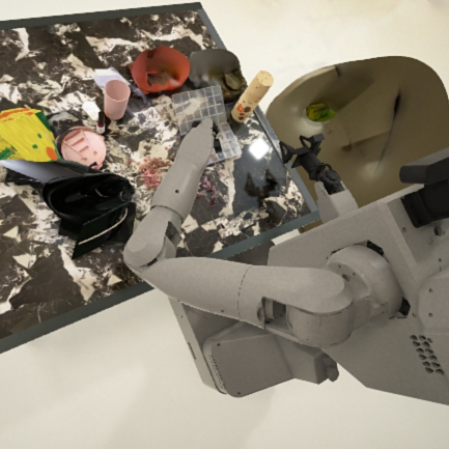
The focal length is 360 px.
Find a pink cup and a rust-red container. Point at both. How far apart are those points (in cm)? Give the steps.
Pink cup: at (121, 89), depth ~ 120.3 cm
Rust-red container: at (156, 72), depth ~ 133.1 cm
Difference in the image plane ~ 14.7 cm
Depth difference = 133.1 - 120.3 = 12.8 cm
Distance = sqrt(difference in the image plane**2 + depth difference**2) = sqrt(14.7**2 + 12.8**2) = 19.5 cm
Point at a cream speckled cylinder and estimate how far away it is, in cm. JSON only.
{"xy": [248, 99], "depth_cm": 128.9}
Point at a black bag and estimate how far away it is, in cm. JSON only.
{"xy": [61, 179], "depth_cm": 106.4}
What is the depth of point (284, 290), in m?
0.643
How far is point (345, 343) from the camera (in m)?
0.842
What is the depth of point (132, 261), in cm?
84.7
